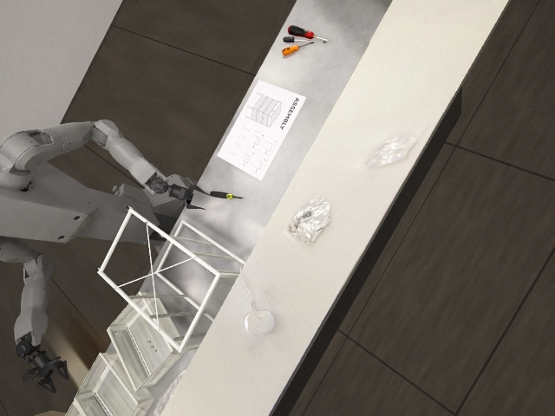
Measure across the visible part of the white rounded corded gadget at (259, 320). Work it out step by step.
Actual size ≈ 6.1 cm
Edges: (259, 311), (259, 334)
Apparent size = 334 - 311 = 23 px
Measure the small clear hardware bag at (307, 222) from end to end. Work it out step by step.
Actual size ≈ 14.7 cm
Edges: (295, 239), (325, 199)
Apparent size = sqrt((325 - 295)^2 + (239 - 199)^2) = 50 px
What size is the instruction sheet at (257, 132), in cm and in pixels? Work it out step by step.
Actual size ≈ 40.7 cm
Edges: (239, 167), (282, 88)
Apparent size = sqrt((282 - 239)^2 + (167 - 88)^2) = 90 px
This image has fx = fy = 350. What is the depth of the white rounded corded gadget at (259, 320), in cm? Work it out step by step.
Distance = focal length * actual size / apparent size = 350 * 6.1 / 23 = 92.8 cm
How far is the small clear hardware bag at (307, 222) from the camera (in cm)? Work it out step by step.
Distance = focal length * actual size / apparent size = 350 * 14.7 / 50 = 102.9 cm
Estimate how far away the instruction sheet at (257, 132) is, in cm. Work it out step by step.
Distance = focal length * actual size / apparent size = 350 * 40.7 / 90 = 158.3 cm
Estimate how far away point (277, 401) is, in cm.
100.0
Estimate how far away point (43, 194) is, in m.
1.407
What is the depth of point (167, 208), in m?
2.197
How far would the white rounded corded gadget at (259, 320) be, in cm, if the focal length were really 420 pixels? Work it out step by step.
Distance = focal length * actual size / apparent size = 420 * 6.1 / 23 = 111.4 cm
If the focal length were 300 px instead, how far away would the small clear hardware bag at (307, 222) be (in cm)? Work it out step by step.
Distance = focal length * actual size / apparent size = 300 * 14.7 / 50 = 88.2 cm
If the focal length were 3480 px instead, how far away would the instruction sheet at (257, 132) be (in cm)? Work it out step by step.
Distance = focal length * actual size / apparent size = 3480 * 40.7 / 90 = 1573.7 cm
